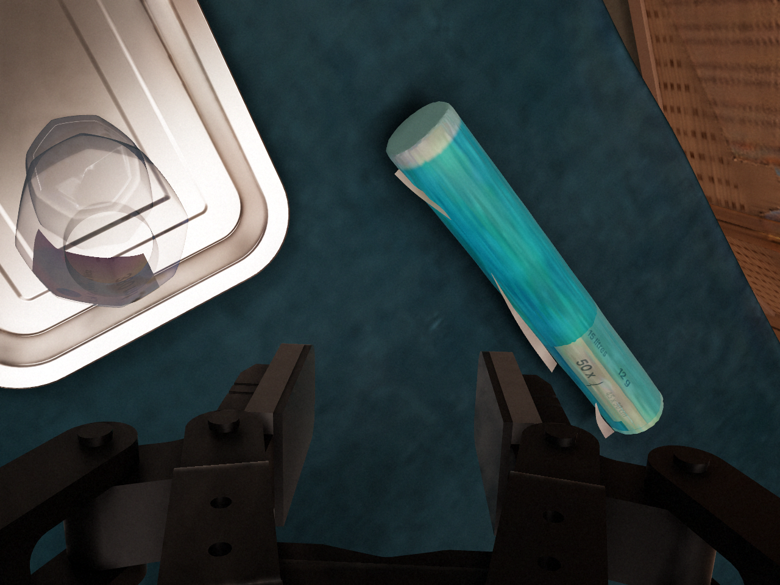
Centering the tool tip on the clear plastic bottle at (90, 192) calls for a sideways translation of 99 mm left.
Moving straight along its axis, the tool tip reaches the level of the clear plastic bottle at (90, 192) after 86 mm.
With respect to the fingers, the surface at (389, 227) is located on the left.
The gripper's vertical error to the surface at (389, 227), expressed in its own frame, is 24 mm down.
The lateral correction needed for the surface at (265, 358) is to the left.
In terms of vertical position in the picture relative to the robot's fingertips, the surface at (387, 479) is further down.
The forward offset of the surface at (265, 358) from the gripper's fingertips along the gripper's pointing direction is 279 mm.
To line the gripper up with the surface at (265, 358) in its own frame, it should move 86 mm left and 100 mm down.
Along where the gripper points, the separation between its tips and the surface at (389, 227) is 311 mm.
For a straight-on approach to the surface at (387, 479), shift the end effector 12 mm left and 209 mm down.
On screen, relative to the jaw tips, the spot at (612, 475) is lower.
